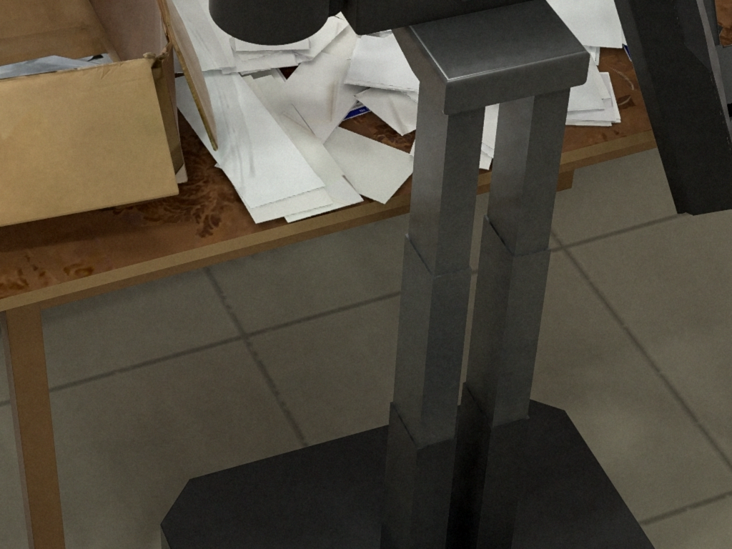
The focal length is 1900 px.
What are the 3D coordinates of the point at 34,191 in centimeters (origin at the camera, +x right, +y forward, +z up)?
(-36.5, 209.4, 9.2)

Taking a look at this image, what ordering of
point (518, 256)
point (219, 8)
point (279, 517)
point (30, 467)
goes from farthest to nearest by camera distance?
point (279, 517)
point (30, 467)
point (518, 256)
point (219, 8)

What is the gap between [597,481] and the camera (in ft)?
8.610

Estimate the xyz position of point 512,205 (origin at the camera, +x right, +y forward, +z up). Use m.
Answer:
(0.155, 2.010, 0.073)

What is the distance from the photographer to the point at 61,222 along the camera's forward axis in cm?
219.1

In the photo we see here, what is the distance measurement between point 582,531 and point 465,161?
81.3 cm

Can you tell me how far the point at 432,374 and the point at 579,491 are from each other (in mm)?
576

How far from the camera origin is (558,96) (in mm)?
1904

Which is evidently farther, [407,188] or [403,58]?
[403,58]

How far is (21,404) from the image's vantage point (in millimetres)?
2256

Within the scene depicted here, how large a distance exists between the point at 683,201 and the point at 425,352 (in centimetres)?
35.8

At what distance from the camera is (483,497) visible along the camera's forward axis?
2295 mm

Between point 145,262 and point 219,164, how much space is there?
177 millimetres

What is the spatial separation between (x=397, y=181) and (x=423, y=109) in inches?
13.45

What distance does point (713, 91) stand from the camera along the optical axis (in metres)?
2.068

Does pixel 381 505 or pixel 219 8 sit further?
pixel 381 505

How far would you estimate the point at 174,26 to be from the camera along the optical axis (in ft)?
7.140

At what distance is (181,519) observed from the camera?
2545mm

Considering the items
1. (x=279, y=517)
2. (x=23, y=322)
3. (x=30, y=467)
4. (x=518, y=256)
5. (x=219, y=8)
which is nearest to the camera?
(x=219, y=8)

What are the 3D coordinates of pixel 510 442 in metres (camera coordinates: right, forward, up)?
(0.171, 2.243, -0.198)

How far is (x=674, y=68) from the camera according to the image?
205.4cm

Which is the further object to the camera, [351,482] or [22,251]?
[351,482]

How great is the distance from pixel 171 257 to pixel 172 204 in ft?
0.286
